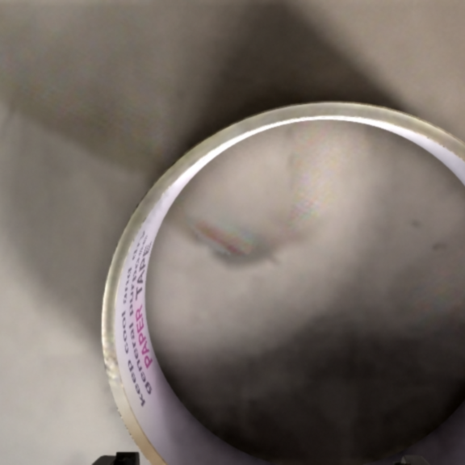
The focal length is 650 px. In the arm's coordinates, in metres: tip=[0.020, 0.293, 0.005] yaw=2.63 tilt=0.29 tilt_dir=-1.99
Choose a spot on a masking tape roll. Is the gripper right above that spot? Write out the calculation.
Masking tape roll: at (154, 404)
Spot straight below the gripper: (275, 362)
Gap right in the picture ~ -0.024 m
Gap up in the picture ~ -0.004 m
Picture right, in the arm's axes = (cos(yaw), sin(yaw)) = (cos(2.63), sin(2.63)) = (-0.872, 0.490)
Picture up, in the arm's axes = (-sin(yaw), cos(yaw)) = (-0.490, -0.872)
Move = gap right * picture right + gap up * picture up = -0.024 * (-0.872, 0.490) + (-0.004) * (-0.490, -0.872) = (0.023, -0.008) m
New position = tip + move = (0.020, 0.293) + (0.023, -0.008) = (0.043, 0.285) m
Distance to move = sqrt(0.023**2 + (-0.008)**2) = 0.024 m
Lined up (within 0.02 m)? 0.024 >= 0.02, so no
